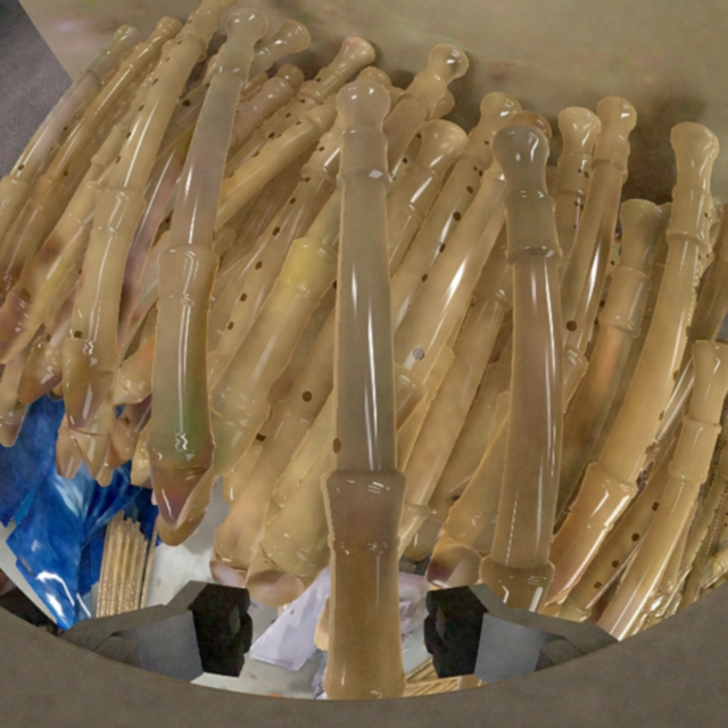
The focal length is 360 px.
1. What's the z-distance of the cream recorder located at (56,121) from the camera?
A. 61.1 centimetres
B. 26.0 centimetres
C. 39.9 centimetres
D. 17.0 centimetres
D
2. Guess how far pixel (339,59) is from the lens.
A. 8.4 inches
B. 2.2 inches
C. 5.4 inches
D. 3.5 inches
A
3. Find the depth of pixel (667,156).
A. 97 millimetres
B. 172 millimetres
B
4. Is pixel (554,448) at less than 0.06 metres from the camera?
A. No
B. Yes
A
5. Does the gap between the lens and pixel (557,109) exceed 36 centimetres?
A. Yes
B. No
B
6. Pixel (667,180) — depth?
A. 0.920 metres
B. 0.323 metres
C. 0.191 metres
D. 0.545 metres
C
